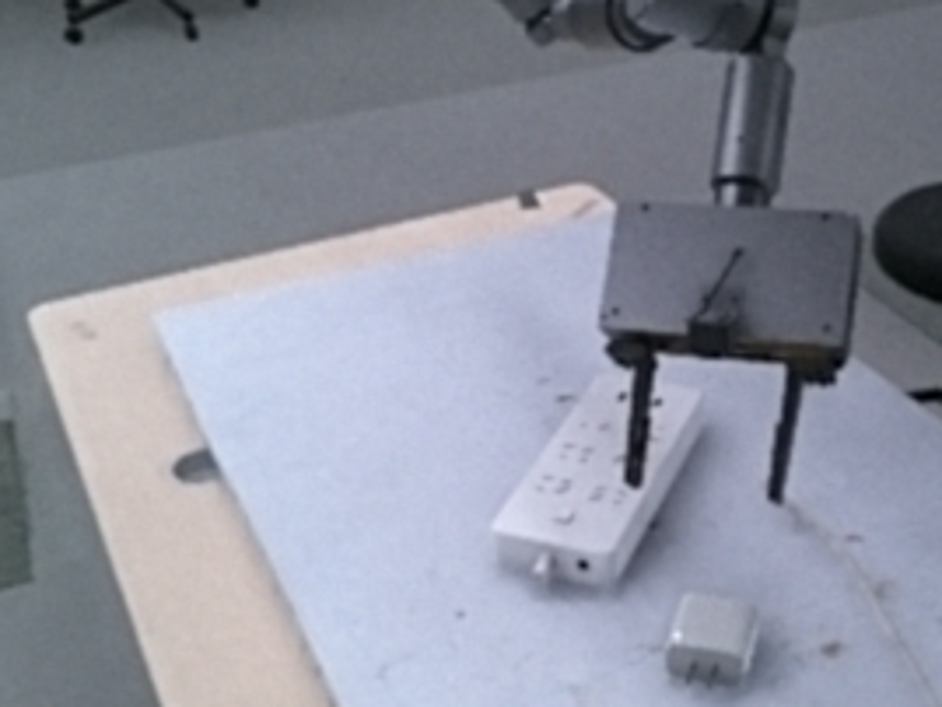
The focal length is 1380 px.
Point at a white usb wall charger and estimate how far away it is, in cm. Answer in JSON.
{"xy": [726, 645], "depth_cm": 80.5}
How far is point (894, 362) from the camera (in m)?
2.428
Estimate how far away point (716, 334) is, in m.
0.788
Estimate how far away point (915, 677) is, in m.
0.807
